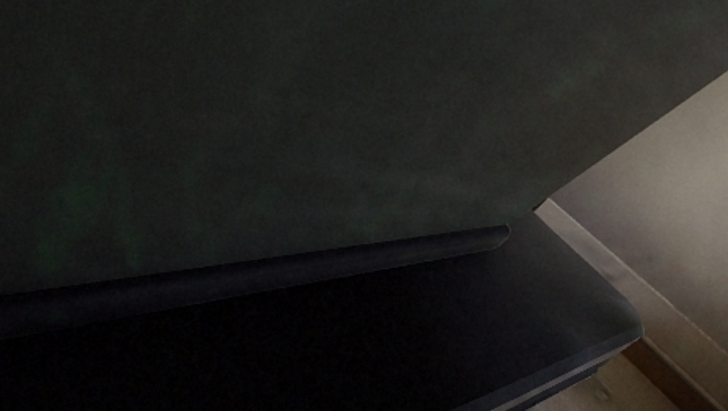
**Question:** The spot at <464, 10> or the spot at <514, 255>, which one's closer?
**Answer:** the spot at <464, 10>

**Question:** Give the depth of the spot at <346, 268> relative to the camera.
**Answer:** 29.0 centimeters

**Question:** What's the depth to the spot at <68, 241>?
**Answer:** 15.6 centimeters

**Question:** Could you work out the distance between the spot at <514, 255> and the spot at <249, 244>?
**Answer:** 24.8 centimeters

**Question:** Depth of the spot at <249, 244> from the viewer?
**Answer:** 22.4 centimeters

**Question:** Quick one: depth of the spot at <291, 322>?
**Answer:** 26.4 centimeters

